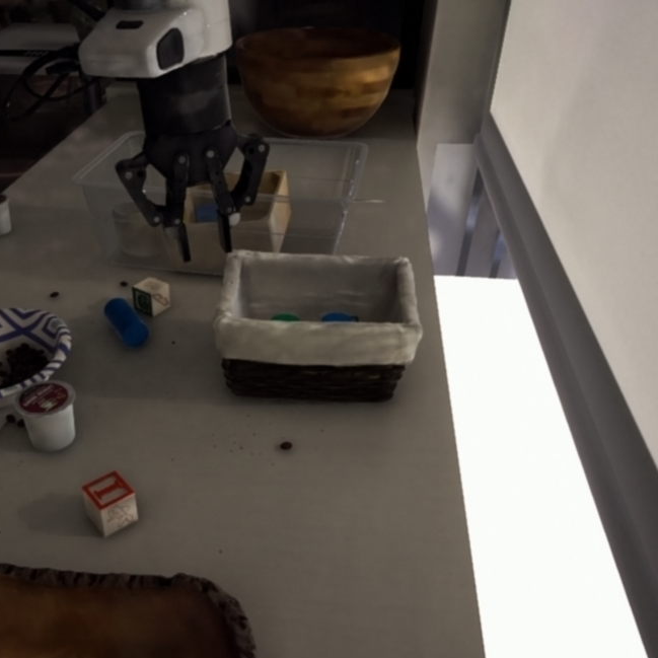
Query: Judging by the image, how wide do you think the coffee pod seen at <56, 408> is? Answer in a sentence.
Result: The width across the coffee pod seen at <56, 408> works out to 4.1 cm.
